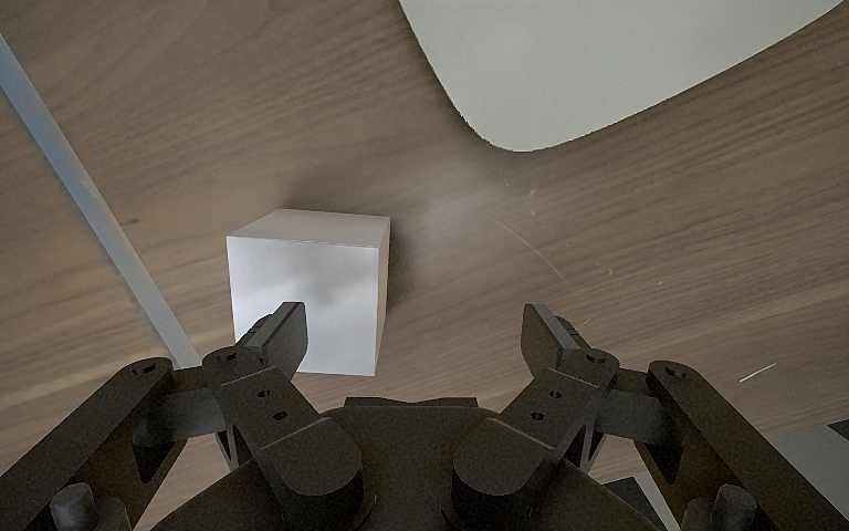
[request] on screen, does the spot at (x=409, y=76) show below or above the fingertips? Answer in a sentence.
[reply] In the 2D image, the spot at (x=409, y=76) is above the fingertips.
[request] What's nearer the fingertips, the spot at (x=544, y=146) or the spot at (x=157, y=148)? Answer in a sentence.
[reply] Closest is the spot at (x=544, y=146).
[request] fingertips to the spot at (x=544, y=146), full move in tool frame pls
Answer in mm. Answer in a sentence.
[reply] Go 65 mm right, 67 mm up and 56 mm forward.
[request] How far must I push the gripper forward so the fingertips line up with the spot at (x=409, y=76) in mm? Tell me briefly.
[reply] 81 mm in the pointing direction.
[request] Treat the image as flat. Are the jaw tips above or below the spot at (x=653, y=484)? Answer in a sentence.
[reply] In the image, the jaw tips are above the spot at (x=653, y=484).
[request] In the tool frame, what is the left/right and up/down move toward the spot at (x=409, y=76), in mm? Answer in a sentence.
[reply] Go 3 mm left and 103 mm up.
